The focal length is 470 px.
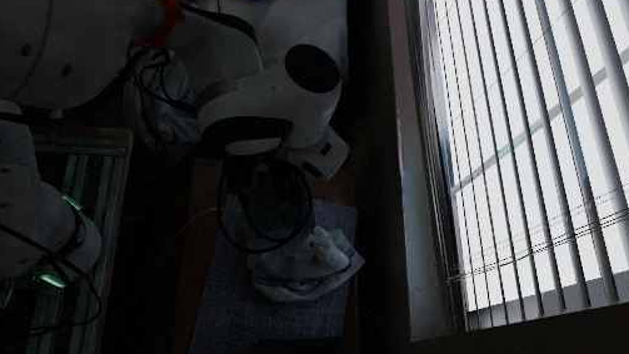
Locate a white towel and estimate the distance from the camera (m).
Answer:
(274, 288), 1.078 m

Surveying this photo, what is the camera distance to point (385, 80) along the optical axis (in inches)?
52.37

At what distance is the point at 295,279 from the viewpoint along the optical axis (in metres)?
1.084

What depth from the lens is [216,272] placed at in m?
1.089

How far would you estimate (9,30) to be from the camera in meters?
0.324

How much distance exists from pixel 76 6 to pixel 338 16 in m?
1.159

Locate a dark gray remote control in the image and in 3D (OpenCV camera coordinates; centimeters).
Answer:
[300,352], at (-3.1, 38.1, 103.7)

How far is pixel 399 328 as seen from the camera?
1.073 meters

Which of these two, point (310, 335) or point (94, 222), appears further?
point (310, 335)

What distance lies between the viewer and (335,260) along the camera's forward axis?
1.065 metres

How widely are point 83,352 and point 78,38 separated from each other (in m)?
0.699

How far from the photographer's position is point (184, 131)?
4.533 feet

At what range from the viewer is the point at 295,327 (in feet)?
3.541

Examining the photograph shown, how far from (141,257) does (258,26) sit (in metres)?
0.838

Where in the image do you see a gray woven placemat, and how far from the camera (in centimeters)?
[221, 347], 103.2 centimeters

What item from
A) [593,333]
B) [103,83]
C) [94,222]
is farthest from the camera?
[94,222]

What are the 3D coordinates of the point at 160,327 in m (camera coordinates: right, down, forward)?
(-0.520, 0.507, 1.587)

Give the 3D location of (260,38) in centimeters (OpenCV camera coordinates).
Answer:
(-15.5, -39.8, 134.8)

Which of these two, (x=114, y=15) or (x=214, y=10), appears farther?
(x=214, y=10)

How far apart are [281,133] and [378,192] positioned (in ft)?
2.568
